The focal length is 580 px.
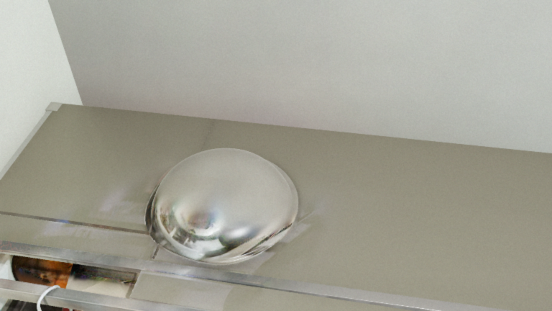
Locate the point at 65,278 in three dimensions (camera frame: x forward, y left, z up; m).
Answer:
(1.595, 0.576, -0.336)

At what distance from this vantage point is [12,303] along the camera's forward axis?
1.545 metres

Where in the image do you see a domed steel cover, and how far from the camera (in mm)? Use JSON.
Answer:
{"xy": [245, 211], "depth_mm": 1272}

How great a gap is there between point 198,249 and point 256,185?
0.632 feet

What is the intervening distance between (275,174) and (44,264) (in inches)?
29.26

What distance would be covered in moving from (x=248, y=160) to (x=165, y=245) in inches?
10.77

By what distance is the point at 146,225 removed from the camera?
1353mm

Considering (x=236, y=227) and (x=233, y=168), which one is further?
(x=233, y=168)

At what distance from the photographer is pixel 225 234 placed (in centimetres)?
124.9

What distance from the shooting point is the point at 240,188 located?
1.308 meters

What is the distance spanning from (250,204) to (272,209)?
0.174 ft

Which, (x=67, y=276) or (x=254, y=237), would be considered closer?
(x=254, y=237)

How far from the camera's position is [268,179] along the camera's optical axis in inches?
52.97

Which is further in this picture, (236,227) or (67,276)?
(67,276)

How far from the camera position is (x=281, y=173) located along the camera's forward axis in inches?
57.60

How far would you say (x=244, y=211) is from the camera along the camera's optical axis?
4.172 feet

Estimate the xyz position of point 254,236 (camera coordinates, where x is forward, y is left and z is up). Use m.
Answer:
(1.263, 0.046, -0.176)

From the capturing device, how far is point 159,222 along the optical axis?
4.306 feet
